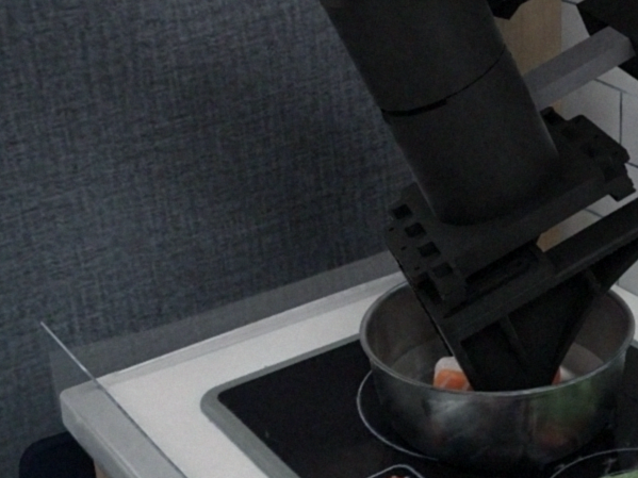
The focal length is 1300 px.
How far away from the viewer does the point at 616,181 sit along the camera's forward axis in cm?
50.2

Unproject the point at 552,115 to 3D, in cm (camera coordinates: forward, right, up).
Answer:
(55.9, 10.1, 5.4)

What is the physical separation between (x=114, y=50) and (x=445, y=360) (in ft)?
0.816

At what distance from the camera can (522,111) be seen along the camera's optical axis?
0.499m

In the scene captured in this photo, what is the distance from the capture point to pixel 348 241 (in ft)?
2.664

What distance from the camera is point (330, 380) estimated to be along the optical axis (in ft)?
2.053

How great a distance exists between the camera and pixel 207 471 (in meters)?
0.575

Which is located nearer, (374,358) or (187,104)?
(374,358)

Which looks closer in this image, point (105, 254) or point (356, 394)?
point (356, 394)

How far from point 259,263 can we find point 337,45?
0.452ft

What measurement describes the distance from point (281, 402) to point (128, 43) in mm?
212

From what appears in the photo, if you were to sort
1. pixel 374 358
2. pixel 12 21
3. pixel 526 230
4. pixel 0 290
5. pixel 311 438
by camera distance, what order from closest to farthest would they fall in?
pixel 526 230
pixel 374 358
pixel 311 438
pixel 12 21
pixel 0 290

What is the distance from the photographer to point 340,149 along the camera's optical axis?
2.575 feet

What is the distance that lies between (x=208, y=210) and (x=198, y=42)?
99 mm

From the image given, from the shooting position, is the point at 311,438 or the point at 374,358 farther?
the point at 311,438

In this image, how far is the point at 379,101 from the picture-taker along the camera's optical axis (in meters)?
0.498

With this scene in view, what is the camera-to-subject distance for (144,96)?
0.705 metres

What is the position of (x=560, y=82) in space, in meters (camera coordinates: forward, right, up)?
(0.510, 0.096, 0.062)

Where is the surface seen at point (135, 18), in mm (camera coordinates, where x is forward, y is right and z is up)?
(687, -96, 116)

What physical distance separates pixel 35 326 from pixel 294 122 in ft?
0.606

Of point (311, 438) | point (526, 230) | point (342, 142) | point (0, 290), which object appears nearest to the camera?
point (526, 230)

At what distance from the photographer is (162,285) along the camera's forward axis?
0.752 metres

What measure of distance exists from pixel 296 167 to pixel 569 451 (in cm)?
29.0
